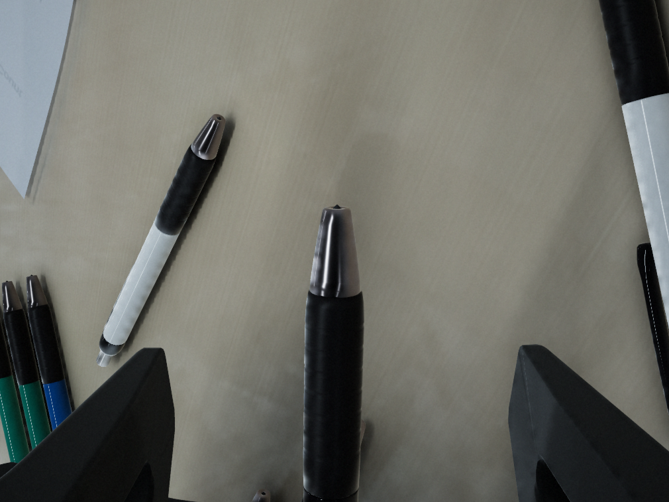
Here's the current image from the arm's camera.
**Find how much deeper the green writing instrument near (31,387) is than the white writing utensil near (182,202) in this image. (Unit: centimetres)**
Approx. 12.5 centimeters.

**Find how much deeper the surface at (534,4) is than the black writing instrument near (340,463) in this image. (Unit: centimetres)**
Approx. 4.6 centimeters.

**What's the range from the camera to the blue writing instrument near (49,345), in centimetres?**
Approx. 39.8 centimeters.

**Tell me how far it is between the blue writing instrument near (49,345) and the white writing utensil near (182,202). (Unit: centimetres)**
Approx. 14.8 centimeters.

